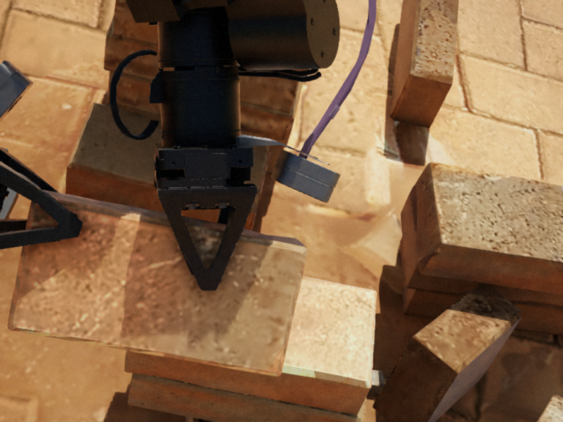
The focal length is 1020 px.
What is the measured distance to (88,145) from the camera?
105.4 cm

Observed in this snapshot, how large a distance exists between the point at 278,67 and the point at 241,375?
26.7 cm

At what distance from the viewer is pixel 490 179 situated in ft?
3.206

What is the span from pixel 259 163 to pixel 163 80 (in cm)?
36.8

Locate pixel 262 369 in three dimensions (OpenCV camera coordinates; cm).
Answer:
(-1.4, 11.5, 74.1)

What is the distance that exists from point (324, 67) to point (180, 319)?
0.204 meters

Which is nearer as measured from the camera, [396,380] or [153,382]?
[153,382]

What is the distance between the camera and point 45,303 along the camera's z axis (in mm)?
713

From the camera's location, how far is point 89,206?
713mm

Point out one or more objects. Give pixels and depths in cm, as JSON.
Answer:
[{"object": "brown brick", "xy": [451, 242], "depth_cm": 91.5}]

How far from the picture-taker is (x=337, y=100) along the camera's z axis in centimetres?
77.7

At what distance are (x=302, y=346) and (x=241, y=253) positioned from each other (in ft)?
0.448

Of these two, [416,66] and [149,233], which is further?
[416,66]

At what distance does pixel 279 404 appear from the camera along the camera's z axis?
0.851m

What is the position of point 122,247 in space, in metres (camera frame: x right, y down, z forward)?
(-0.111, 0.026, 0.716)

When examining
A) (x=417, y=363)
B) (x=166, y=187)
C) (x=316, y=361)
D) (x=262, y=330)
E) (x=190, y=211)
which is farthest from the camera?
(x=190, y=211)

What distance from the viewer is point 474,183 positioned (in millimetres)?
968

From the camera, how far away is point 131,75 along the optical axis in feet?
3.461
